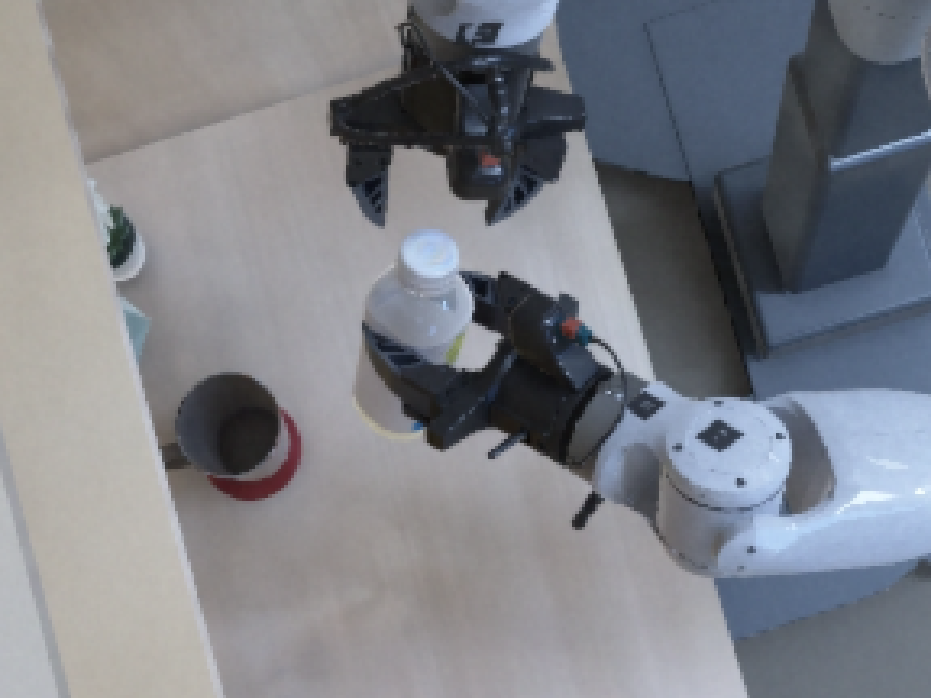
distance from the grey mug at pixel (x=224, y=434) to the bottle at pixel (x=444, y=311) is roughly 0.44 m
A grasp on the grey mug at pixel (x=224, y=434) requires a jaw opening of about 0.10 m.
